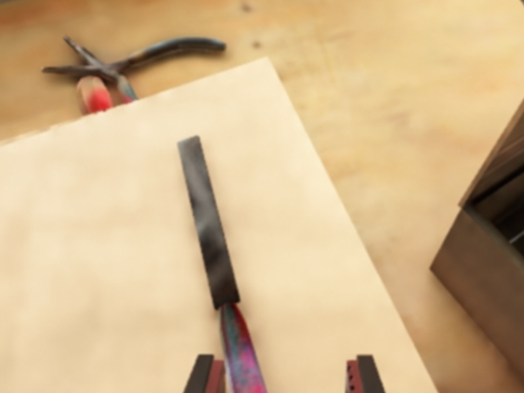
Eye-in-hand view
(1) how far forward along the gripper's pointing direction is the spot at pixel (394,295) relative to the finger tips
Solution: 6.5 in
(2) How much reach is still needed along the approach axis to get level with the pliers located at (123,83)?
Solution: 11.6 in
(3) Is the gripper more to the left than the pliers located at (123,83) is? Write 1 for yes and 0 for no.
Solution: 0
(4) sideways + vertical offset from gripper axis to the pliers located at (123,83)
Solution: left 5.3 in, up 2.1 in
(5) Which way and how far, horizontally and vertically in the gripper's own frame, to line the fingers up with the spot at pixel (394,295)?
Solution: right 2.7 in, down 2.5 in
